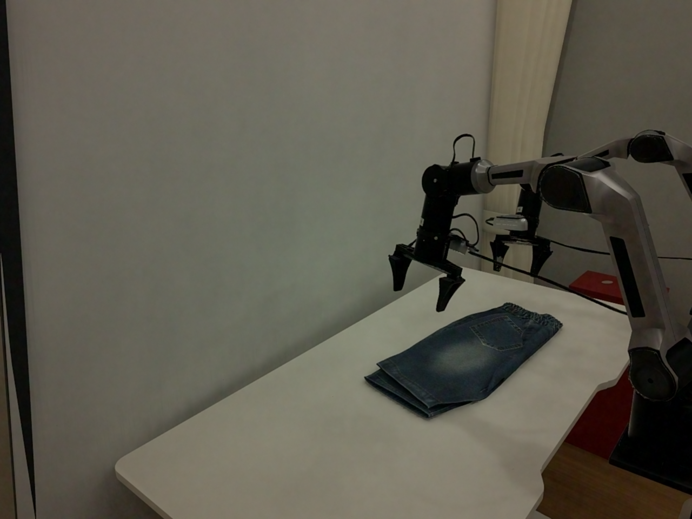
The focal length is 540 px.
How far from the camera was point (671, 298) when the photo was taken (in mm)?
1860

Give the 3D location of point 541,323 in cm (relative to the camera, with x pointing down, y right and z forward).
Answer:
(15.6, 48.0, 132.4)

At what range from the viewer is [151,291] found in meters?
0.957

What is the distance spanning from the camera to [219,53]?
97.9 centimetres

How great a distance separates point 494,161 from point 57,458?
167.6cm

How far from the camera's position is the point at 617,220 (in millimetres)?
722

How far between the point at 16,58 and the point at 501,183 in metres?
0.718

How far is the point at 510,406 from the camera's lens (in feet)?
3.496

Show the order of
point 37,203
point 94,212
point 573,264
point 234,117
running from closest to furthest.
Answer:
1. point 37,203
2. point 94,212
3. point 234,117
4. point 573,264

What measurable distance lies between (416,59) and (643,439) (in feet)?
3.720

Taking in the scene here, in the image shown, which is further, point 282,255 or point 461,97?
point 461,97

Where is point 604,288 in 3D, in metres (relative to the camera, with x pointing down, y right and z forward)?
(0.099, 0.884, 1.847)

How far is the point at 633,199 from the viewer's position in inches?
28.22

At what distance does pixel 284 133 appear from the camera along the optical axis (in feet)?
3.776

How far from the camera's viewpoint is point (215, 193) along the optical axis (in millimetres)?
1032

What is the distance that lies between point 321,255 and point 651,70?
49.18 inches

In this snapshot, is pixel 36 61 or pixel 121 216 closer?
pixel 36 61

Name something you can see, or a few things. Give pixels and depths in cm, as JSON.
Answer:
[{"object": "blue denim pants", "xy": [465, 370], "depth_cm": 114.8}]
